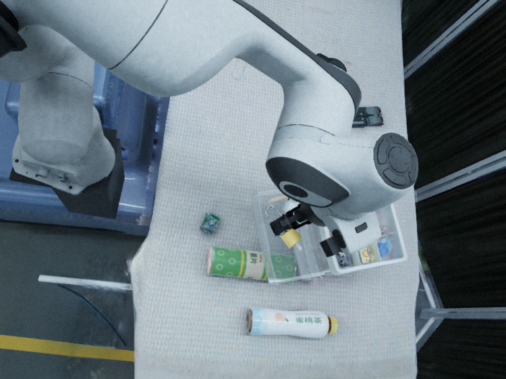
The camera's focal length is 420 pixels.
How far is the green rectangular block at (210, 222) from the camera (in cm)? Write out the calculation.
Actual size ≈ 4.8 cm
Edge pixels: (206, 232), (214, 214)
Size in the image = sqrt((214 - 206)^2 + (232 - 214)^2) = 20 px
Depth = focal length * actual size / size in the image = 420 * 4.8 / 20 = 100.8 cm
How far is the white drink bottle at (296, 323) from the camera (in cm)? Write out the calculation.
Actual size ≈ 20.1 cm
Edge pixels: (246, 320), (330, 325)
Size in the image = sqrt((330 - 246)^2 + (325 - 320)^2) = 84 px
Depth = focal length * actual size / size in the image = 420 * 20.1 / 84 = 100.5 cm
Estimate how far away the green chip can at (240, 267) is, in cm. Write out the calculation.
Actual size ≈ 6.5 cm
Edge pixels: (239, 277), (242, 250)
Size in the image = sqrt((242 - 239)^2 + (277 - 250)^2) = 27 px
Depth = focal length * actual size / size in the image = 420 * 6.5 / 27 = 101.1 cm
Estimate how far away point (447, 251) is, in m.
1.745
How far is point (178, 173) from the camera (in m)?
1.062
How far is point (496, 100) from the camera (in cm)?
145.2
